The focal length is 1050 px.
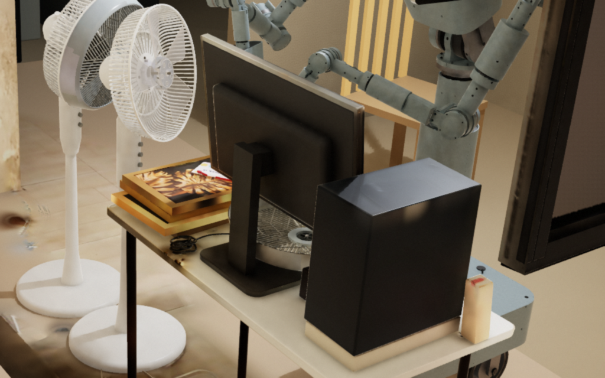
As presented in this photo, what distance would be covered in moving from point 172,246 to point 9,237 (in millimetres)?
1660

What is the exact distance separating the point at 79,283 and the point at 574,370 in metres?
1.654

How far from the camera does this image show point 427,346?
2169mm

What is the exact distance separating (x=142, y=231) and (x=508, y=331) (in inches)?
35.32

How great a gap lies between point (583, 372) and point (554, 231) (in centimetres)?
141.3

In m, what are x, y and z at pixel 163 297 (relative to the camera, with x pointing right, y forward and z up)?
(-0.473, 3.594, -0.370)

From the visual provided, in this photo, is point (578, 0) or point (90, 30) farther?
point (90, 30)

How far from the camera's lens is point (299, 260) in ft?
7.650

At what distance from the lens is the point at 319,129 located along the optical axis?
7.076 feet

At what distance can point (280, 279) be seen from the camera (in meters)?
2.350

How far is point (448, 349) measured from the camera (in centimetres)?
216.5

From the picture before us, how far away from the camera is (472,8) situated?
8.522ft

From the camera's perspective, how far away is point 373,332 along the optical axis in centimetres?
205.4

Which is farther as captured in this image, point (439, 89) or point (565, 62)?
point (439, 89)

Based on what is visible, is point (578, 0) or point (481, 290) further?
point (481, 290)

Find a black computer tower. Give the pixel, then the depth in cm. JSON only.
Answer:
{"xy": [361, 313], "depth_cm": 200.7}

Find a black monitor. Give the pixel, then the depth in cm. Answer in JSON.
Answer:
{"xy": [291, 166], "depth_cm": 223.2}

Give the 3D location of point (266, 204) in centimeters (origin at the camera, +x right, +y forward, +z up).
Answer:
(-9.0, 263.6, -3.9)

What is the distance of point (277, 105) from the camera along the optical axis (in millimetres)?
2246
